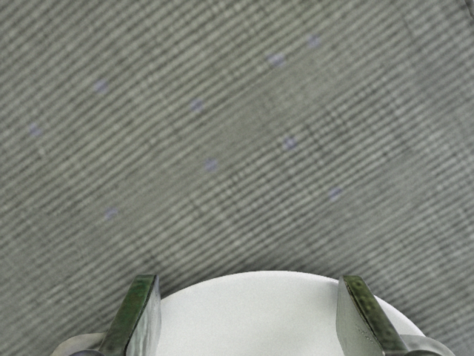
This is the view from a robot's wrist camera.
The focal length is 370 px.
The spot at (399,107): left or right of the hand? right
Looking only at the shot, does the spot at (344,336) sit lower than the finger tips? yes
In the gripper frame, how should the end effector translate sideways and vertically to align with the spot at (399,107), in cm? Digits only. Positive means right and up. 5.0, 6.1
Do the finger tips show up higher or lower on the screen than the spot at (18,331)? higher
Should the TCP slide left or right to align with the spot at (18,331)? left
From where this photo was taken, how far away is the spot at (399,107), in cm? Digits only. 12.3
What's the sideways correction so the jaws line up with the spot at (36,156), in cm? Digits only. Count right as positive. -7.2
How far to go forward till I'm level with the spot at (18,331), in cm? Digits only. 1.0
